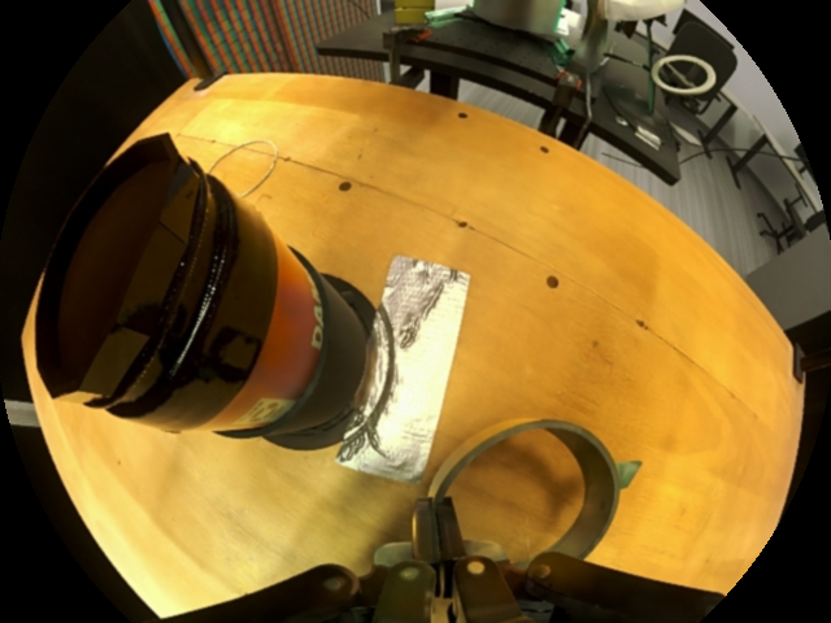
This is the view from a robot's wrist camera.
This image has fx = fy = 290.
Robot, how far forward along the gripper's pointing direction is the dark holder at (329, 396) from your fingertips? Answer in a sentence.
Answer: Along the tool axis, the dark holder at (329, 396) sits beyond the tool tip by 7 millimetres.
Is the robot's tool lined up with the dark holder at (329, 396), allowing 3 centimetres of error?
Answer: No
